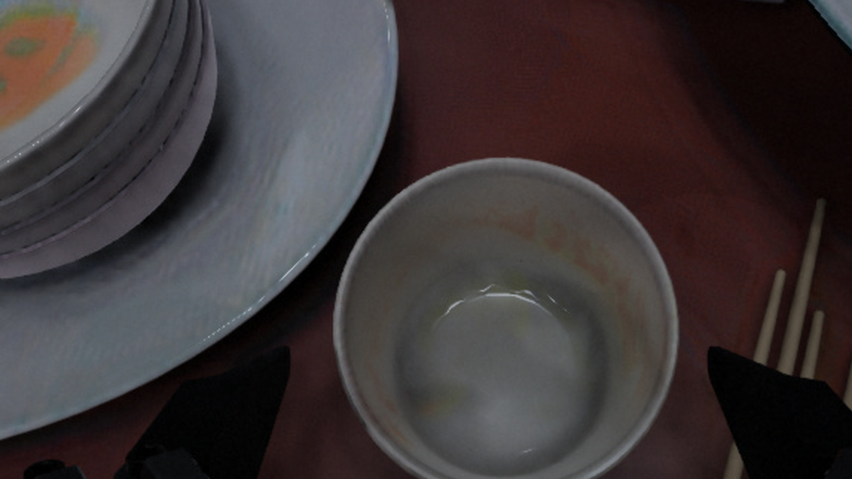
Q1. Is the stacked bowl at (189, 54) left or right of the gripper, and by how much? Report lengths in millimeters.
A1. Left: 74 millimeters

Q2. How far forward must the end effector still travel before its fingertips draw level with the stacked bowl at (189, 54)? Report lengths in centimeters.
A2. 1.8 centimeters

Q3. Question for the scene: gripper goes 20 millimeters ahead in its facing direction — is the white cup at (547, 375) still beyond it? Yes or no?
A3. Yes

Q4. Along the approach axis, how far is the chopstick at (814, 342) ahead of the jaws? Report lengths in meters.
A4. 0.039 meters

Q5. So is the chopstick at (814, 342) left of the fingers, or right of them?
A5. Right

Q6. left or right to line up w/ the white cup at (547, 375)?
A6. Right

